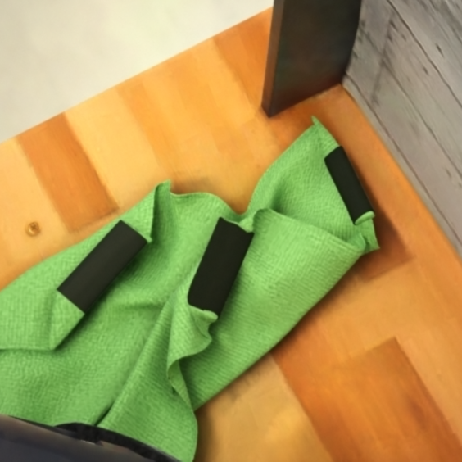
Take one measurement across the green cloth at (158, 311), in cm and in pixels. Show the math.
True size: about 10.3 cm
Endpoints: (103, 227), (214, 396)
Apparent size = sqrt((214 - 103)^2 + (396 - 227)^2) = 202 px
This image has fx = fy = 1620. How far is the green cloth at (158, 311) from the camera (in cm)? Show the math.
Depth = focal length * true size / apparent size = 1620 * 10.3 / 202 = 82.6 cm
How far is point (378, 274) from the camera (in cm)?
83.1
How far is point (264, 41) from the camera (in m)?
0.880
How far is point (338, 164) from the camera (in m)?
0.836
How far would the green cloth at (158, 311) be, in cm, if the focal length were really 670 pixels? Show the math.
Depth = focal length * true size / apparent size = 670 * 10.3 / 202 = 34.2 cm
